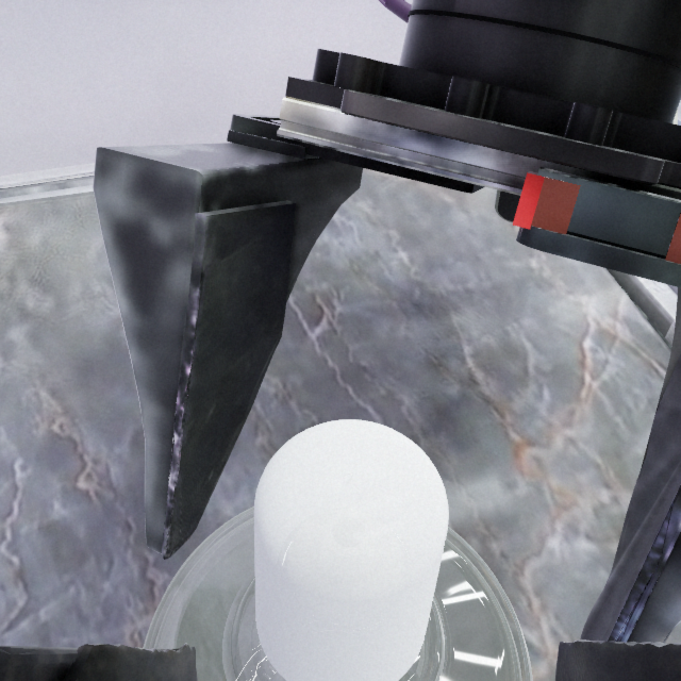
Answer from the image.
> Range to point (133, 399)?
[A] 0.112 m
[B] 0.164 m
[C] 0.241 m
[C]
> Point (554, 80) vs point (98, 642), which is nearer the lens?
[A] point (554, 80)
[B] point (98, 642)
[A]
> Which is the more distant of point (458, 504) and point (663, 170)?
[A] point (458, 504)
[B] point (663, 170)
[A]
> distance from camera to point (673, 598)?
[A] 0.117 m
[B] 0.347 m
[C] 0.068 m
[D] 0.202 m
[A]
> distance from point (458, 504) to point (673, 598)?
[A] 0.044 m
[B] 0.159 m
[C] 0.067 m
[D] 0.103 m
[D]
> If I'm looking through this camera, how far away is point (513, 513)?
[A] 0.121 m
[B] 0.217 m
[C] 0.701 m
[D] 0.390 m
[B]
